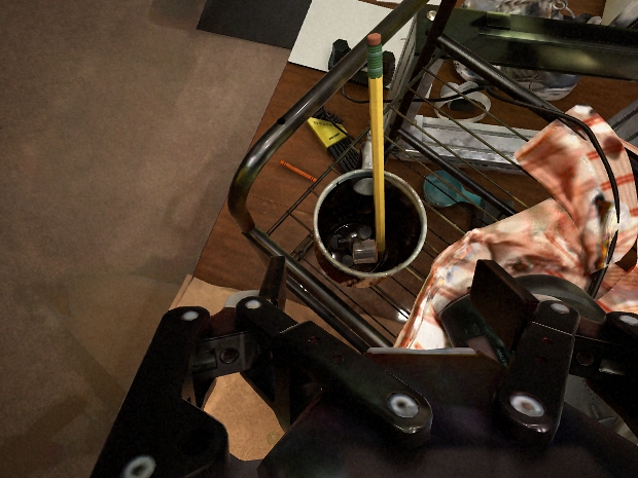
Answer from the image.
In terms of distance to the camera, which is greater: pixel <497, 324> or pixel <82, 271>?
(A) pixel <82, 271> (B) pixel <497, 324>
A
If I'm looking through this camera, how far away is the black cable seen at <601, 152>?
(A) 18.4 in (B) 8.1 in (C) 12.2 in (D) 27.6 in
C
Would you say the yellow pencil seen at <375, 125> or the dark wire rack seen at <308, 103> is farther from the camera?
(A) the yellow pencil (B) the dark wire rack
B
how far away is pixel <233, 182> from the camera in this shot
(A) 5.3 in (B) 9.5 in
B
